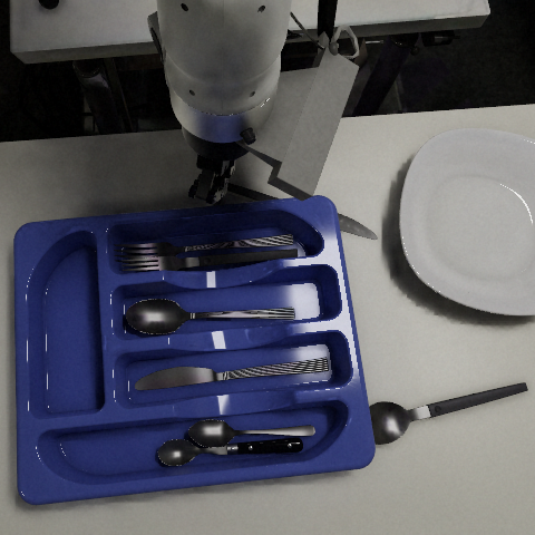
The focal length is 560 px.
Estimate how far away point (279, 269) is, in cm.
58.8
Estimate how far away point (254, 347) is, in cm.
60.2
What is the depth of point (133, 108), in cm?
115.5
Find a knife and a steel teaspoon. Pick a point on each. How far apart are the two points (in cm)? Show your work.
Knife: pixel (159, 378), depth ≈ 59.7 cm
Steel teaspoon: pixel (206, 437), depth ≈ 57.9 cm
Difference across the image ≈ 7.7 cm
Depth difference = 59.7 − 57.9 = 1.8 cm
Distance = √(difference across the image² + depth difference²) = √(7.7² + 1.8²) = 7.9 cm
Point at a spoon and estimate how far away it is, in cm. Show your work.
Position in the image: (161, 320)
Edges: (125, 316), (295, 316)
Size in pixels = 295 − 125 = 170 px
Physical size ≈ 18.4 cm
Distance = focal length × physical size / size in pixels = 560 × 18.4 / 170 = 60.6 cm
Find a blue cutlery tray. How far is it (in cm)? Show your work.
Position in the image: (55, 341)
Edges: (15, 365), (356, 327)
Size in pixels = √((356 − 15)² + (365 − 327)²) = 343 px
Physical size ≈ 34.6 cm
Distance = focal length × physical size / size in pixels = 560 × 34.6 / 343 = 56.5 cm
